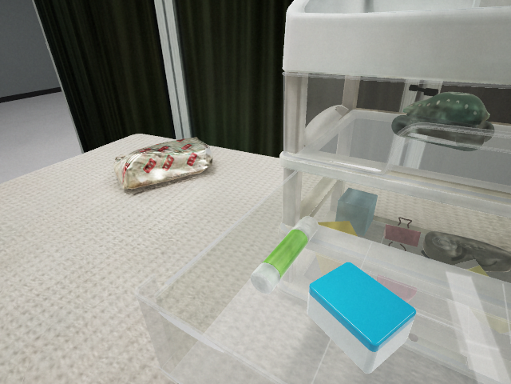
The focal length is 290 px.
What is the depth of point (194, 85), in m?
0.672
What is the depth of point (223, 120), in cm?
70.8
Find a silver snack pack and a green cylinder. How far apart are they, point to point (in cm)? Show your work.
Silver snack pack: at (190, 156), depth ≈ 46.4 cm
Green cylinder: at (275, 263), depth ≈ 17.5 cm
Gap in the image plane ≈ 15.2 cm
Depth gap = 46.4 − 17.5 = 28.9 cm
Total distance = √(gap in the image plane² + depth gap²) = √(15.2² + 28.9²) = 32.7 cm
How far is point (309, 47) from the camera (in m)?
0.162
